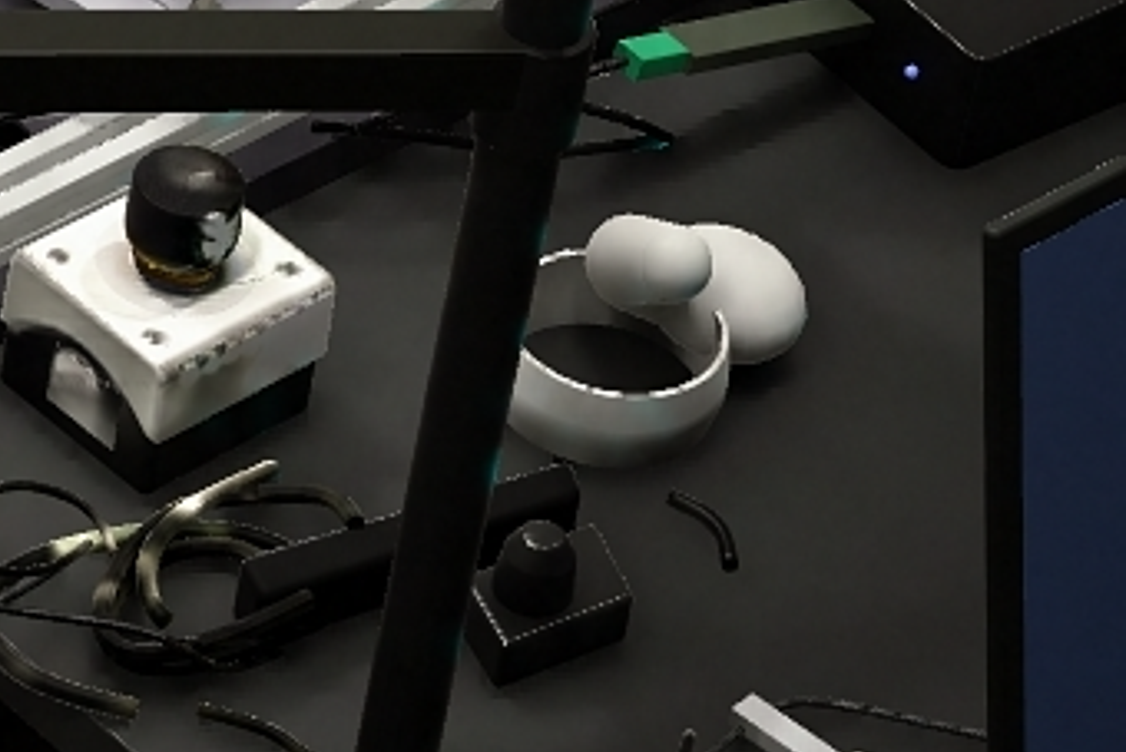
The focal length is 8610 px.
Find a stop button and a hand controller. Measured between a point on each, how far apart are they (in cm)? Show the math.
Stop button: at (94, 329), depth ≈ 279.2 cm
Hand controller: at (680, 296), depth ≈ 284.3 cm
Gap across the image ≈ 19.5 cm
Depth gap = 284.3 − 279.2 = 5.1 cm
Distance = √(gap across the image² + depth gap²) = √(19.5² + 5.1²) = 20.2 cm
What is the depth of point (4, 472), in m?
2.814
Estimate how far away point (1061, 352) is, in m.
2.446
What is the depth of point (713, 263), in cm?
287.6
